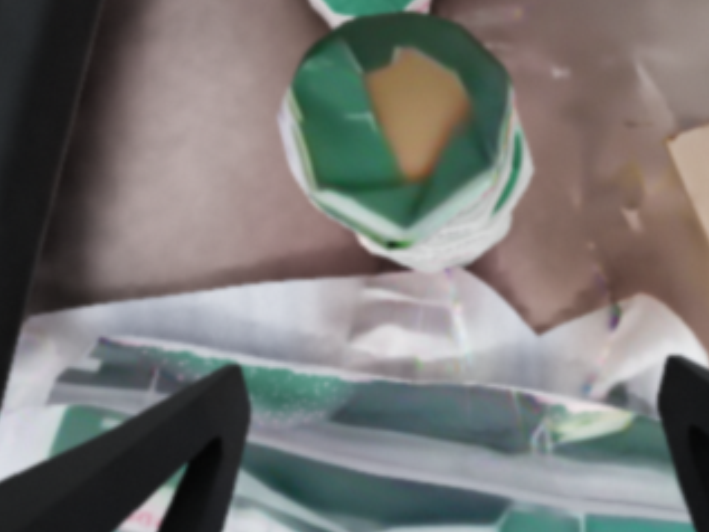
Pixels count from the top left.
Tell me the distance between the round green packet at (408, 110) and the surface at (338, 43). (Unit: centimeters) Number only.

4.1

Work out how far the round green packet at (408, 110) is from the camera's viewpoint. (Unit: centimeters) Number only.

21.7

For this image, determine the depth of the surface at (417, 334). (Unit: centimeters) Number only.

30.0

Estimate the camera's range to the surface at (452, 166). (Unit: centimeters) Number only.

20.8

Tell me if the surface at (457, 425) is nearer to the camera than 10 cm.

No

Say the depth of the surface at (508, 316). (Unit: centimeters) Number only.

30.6

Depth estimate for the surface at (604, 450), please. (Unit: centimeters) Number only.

26.3

